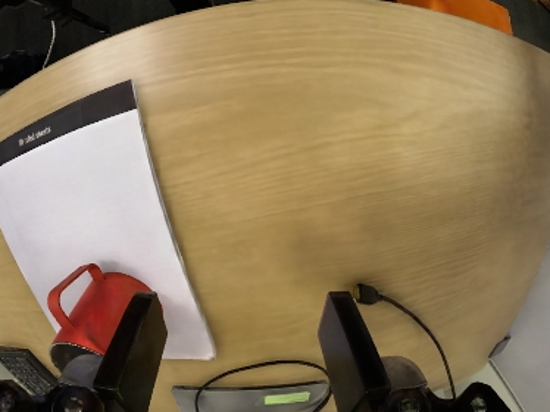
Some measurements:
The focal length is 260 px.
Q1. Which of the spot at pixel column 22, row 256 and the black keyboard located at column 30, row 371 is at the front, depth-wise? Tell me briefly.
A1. Should be the spot at pixel column 22, row 256.

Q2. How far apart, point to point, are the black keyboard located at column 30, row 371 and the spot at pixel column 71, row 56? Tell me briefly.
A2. ~52.5 centimeters

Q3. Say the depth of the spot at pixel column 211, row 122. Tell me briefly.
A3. Roughly 18.6 centimeters.

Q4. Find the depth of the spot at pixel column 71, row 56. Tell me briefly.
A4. It's about 14.5 centimeters away.

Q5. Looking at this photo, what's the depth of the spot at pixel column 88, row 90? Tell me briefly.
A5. Roughly 15.9 centimeters.

